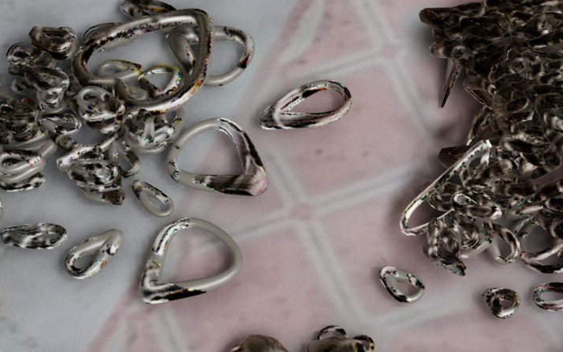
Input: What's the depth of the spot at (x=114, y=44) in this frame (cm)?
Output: 48.8 cm
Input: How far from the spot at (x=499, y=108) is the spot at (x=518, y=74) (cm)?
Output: 1.8 cm
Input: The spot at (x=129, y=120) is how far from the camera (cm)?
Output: 46.4 cm
